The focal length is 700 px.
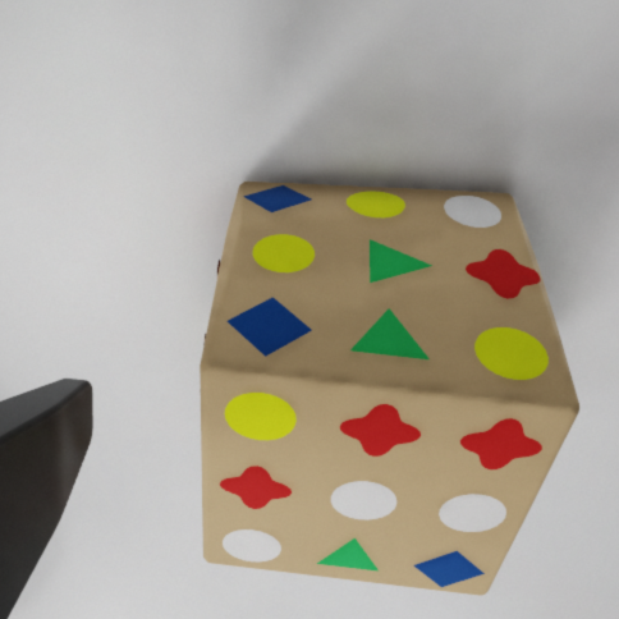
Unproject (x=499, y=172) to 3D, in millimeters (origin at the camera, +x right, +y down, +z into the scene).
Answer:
(38, -27, 140)

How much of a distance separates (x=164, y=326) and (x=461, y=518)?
0.284 ft

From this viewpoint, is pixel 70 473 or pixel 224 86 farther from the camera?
pixel 224 86

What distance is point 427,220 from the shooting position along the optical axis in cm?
13.3

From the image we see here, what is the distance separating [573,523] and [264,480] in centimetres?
13.6

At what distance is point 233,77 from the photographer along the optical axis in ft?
0.428

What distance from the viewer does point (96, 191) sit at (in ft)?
0.488

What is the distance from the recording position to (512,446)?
0.108 metres

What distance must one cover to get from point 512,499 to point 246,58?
0.295 feet

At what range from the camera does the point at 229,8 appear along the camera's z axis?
0.401 ft

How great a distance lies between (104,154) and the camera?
0.143 meters

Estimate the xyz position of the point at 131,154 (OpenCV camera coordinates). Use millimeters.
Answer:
(-36, -32, 142)

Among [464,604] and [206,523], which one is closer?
[206,523]

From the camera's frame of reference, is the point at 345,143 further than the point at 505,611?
No

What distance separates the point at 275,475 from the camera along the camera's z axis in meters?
0.117

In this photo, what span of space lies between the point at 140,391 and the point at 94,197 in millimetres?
61

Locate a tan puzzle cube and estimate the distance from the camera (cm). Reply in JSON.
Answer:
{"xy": [412, 412], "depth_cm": 10.5}

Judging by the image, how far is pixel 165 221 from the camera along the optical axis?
6.01 inches
